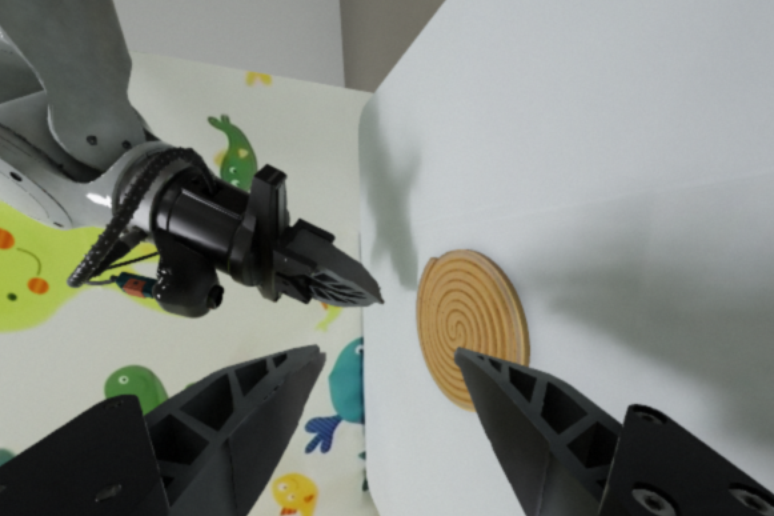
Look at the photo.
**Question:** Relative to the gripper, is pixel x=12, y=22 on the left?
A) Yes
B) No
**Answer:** A

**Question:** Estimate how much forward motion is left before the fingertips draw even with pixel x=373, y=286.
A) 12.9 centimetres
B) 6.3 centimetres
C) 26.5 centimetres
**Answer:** A

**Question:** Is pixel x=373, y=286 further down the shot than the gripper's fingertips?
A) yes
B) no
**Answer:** B

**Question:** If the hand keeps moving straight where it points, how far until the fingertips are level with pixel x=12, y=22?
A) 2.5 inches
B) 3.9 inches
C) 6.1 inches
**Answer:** B

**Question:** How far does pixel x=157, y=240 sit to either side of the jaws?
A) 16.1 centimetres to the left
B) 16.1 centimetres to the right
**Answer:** A

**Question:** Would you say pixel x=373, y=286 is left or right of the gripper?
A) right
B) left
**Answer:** B

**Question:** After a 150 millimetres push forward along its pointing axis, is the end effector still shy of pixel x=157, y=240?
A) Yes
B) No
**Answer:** B

